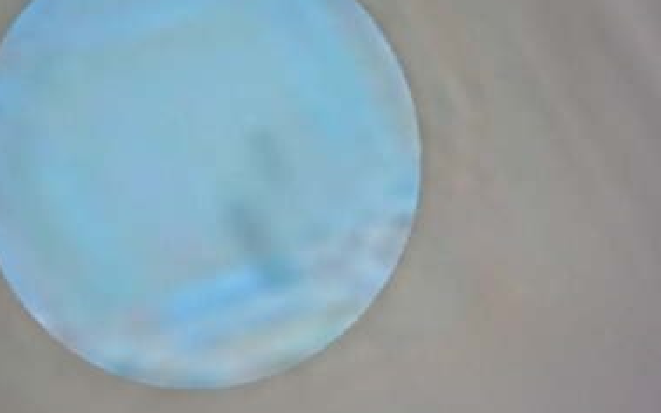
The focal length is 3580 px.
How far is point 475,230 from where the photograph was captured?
1.983 ft

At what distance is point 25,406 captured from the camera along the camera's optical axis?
0.598m

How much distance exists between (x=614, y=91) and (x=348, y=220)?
0.051 meters

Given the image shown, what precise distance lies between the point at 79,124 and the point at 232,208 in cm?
2.9

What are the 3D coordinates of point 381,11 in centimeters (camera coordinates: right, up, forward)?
(0.9, 3.3, 60.9)

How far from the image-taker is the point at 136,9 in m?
0.606

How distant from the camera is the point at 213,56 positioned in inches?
23.81

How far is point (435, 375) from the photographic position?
60.1 centimetres

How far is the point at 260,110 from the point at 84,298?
4.3 centimetres

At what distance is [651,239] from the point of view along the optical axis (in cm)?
60.5

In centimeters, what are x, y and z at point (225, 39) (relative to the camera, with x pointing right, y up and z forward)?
(-1.8, 2.8, 60.5)

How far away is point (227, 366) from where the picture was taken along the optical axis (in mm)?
598

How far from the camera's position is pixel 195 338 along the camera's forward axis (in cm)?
59.9

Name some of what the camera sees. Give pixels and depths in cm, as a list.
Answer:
- light blue round disc (206, 159): 60.3 cm
